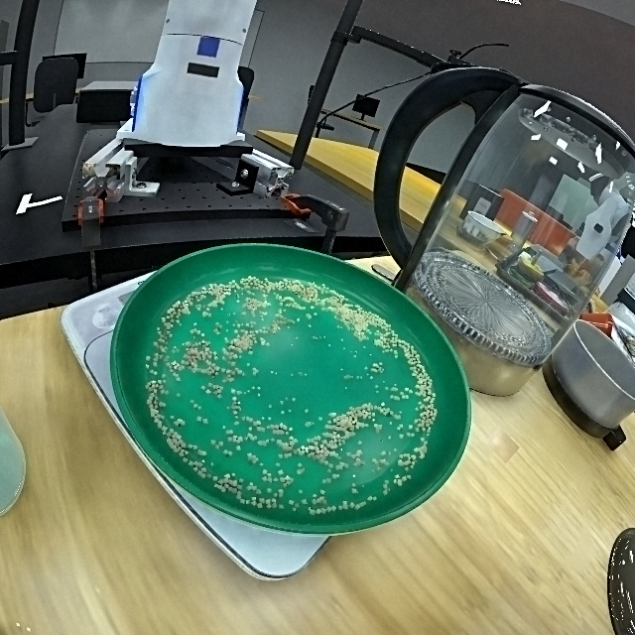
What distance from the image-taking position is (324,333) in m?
0.199

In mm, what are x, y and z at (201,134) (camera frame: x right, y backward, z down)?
(-140, -334, -221)

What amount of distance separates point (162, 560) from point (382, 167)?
292 millimetres

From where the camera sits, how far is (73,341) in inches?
5.84

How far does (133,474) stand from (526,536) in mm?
229

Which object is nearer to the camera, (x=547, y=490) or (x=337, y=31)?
(x=547, y=490)

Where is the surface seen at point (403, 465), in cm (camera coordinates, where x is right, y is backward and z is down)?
(4.1, -13.9, 7.0)

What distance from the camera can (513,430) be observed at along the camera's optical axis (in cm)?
21.4

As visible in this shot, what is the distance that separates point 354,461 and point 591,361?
25.1 centimetres

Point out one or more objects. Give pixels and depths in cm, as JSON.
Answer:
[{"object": "clear glass kettle", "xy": [479, 239], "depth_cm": 19.7}, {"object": "green plate", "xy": [174, 277], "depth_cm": 17.8}]

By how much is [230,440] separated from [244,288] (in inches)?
4.33

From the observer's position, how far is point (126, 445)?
0.134m

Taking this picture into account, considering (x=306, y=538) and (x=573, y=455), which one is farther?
(x=573, y=455)

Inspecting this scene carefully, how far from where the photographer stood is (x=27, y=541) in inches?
3.02

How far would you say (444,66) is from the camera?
0.604 feet

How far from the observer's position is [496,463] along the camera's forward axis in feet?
0.607

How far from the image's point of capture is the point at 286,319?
0.648ft

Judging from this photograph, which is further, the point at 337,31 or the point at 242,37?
the point at 337,31
